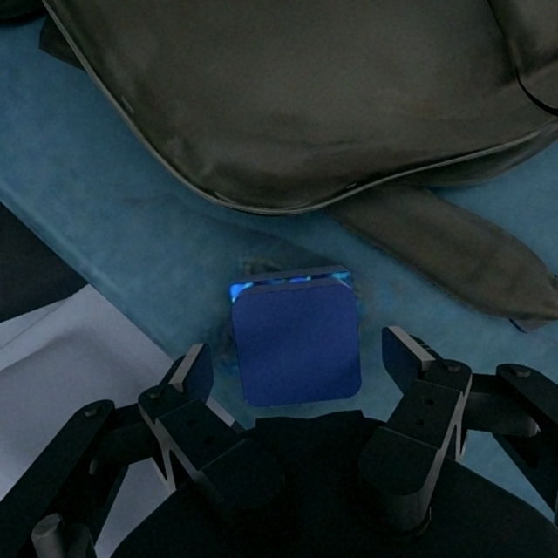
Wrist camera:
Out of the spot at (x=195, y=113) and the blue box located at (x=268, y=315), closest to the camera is the spot at (x=195, y=113).
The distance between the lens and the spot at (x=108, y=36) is 9.9 cm.
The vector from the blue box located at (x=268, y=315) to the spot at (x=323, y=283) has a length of 3.0 cm.
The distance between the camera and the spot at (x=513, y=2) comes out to 10.9 cm.
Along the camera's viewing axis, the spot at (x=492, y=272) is 17.0 cm out.
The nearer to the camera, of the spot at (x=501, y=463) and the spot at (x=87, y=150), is the spot at (x=87, y=150).
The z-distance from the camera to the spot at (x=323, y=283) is 14.0 cm.
